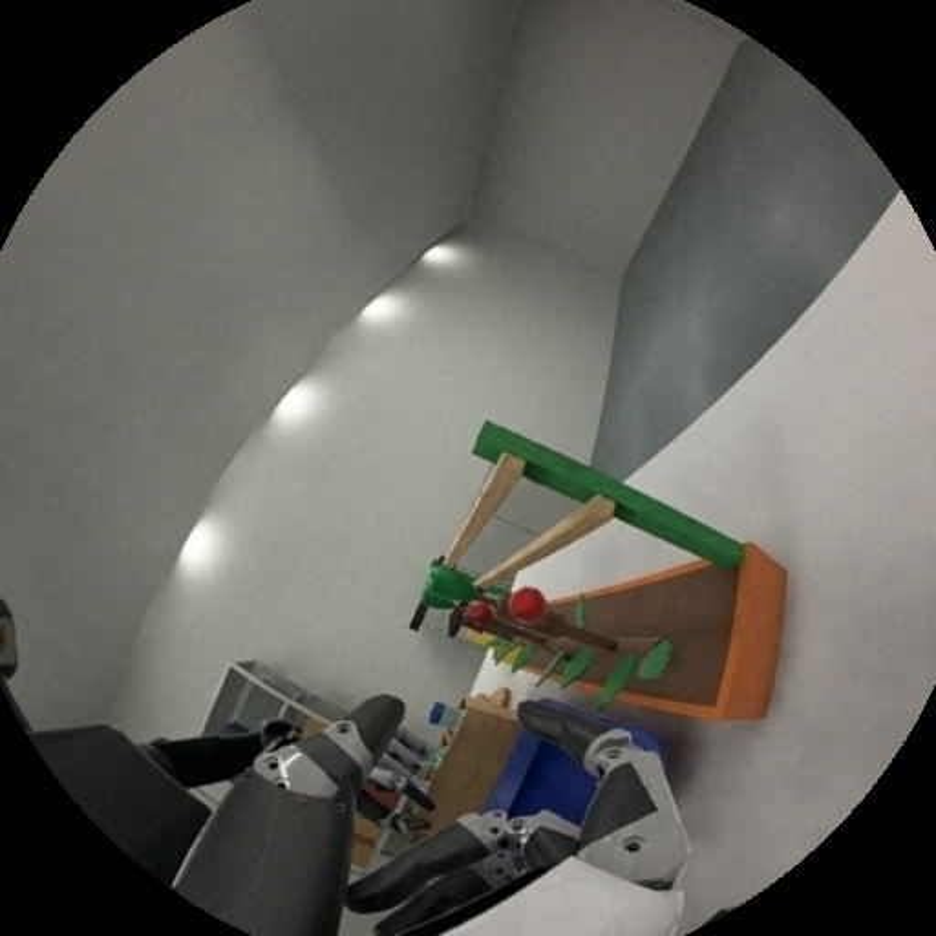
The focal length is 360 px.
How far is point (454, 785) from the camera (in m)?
0.30
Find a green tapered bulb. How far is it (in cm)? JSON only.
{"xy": [452, 585], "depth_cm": 16.5}
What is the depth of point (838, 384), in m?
0.13
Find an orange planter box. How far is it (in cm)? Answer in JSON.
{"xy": [723, 607], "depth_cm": 13.7}
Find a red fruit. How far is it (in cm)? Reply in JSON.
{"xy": [521, 606], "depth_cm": 13.7}
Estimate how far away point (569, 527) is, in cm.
15.6
